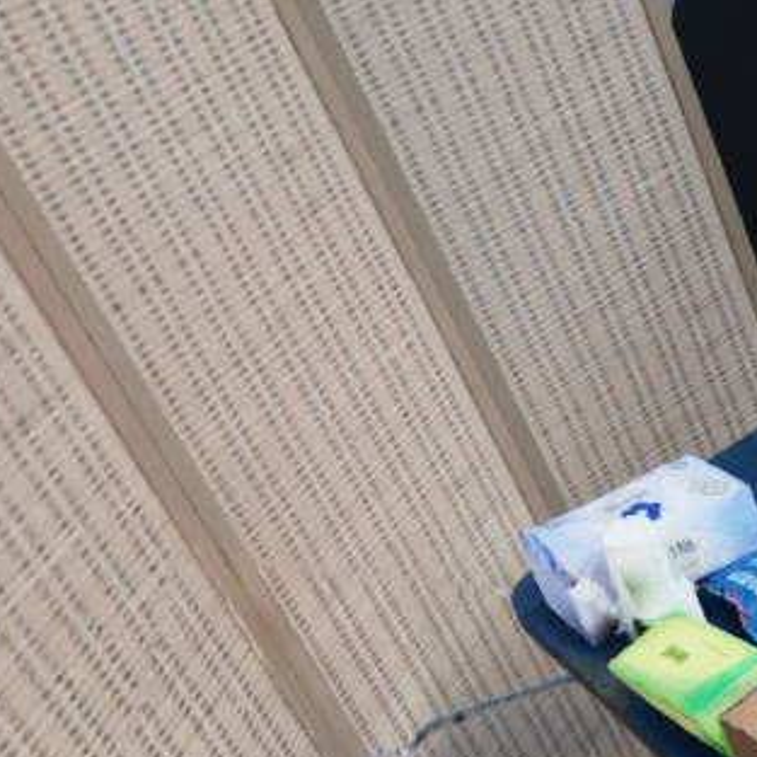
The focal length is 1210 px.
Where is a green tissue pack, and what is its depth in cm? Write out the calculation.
Location: (695, 673)
Opposite edges: (668, 715), (725, 633)
Apparent size = sqrt((725 - 668)^2 + (715 - 633)^2) = 100 px
True size ≈ 8.8 cm
Distance from the camera = focal length * true size / apparent size = 1210 * 8.8 / 100 = 106.5 cm
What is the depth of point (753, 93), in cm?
255.3
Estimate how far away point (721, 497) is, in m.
1.184
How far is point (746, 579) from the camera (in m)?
1.141
